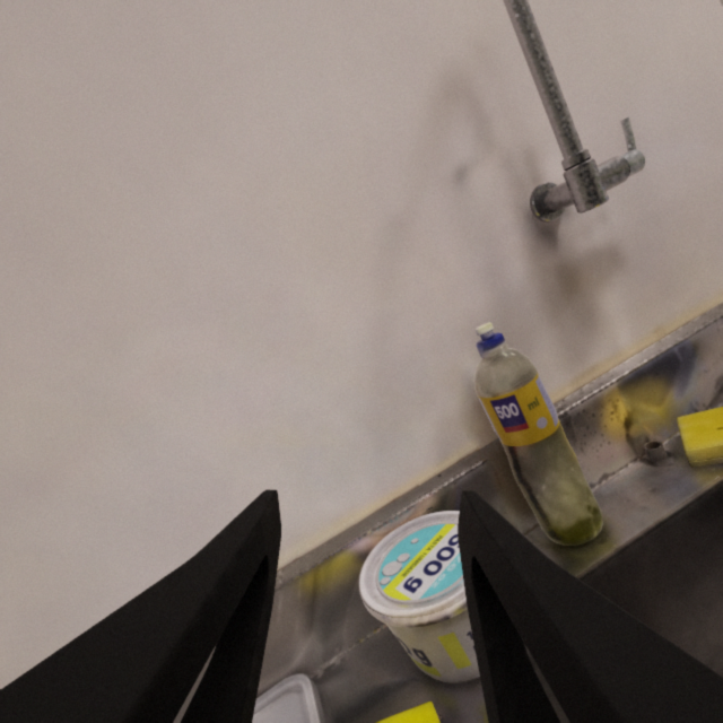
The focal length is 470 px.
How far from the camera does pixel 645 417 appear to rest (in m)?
0.51

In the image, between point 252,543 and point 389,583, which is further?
point 389,583

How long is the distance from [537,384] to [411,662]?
0.26 m

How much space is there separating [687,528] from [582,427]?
0.12 meters

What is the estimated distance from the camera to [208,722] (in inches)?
3.30

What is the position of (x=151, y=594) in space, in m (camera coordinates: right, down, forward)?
(-0.030, 0.034, 0.068)

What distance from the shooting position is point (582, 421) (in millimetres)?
490

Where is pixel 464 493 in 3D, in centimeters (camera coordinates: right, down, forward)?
(2.4, 3.0, 10.8)

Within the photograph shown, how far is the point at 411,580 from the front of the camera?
36.9 centimetres

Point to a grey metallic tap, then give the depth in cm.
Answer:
(578,189), 41.1 cm

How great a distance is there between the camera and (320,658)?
43.8 cm

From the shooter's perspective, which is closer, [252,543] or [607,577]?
[252,543]

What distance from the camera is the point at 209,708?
0.280 ft

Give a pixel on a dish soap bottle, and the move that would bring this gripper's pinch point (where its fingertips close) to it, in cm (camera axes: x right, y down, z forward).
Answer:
[533,440], offset (14.9, 3.2, 29.5)

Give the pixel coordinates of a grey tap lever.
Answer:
(633, 163)

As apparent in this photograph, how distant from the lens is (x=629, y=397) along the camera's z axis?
50.2 centimetres

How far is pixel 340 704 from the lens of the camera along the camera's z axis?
392 millimetres

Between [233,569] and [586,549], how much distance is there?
435 millimetres

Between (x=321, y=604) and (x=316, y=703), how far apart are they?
0.243ft

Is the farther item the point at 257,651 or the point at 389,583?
the point at 389,583
